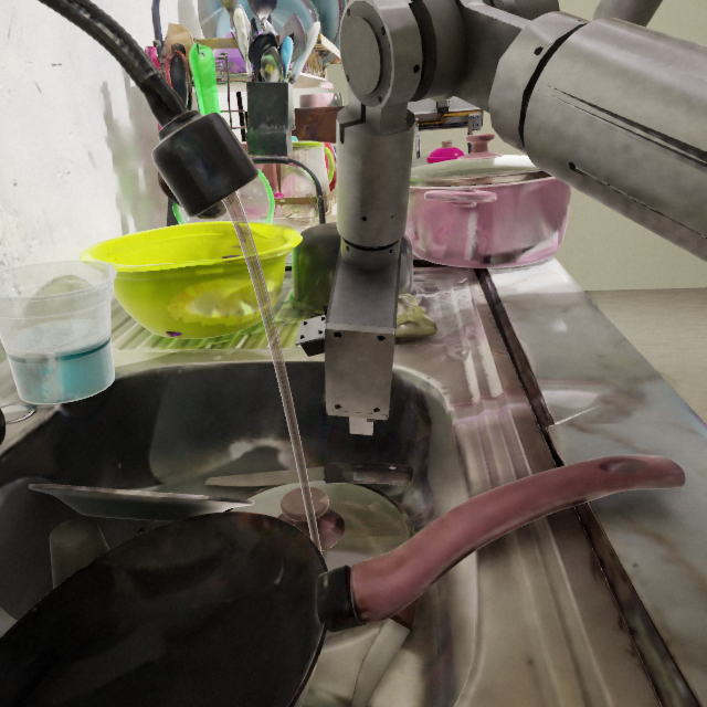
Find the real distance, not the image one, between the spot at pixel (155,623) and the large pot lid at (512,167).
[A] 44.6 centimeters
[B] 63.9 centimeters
[B]
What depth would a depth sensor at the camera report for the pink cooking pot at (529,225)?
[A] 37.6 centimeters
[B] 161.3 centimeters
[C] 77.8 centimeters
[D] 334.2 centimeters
[C]
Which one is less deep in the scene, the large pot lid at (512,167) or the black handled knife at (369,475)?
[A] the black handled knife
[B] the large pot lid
[A]
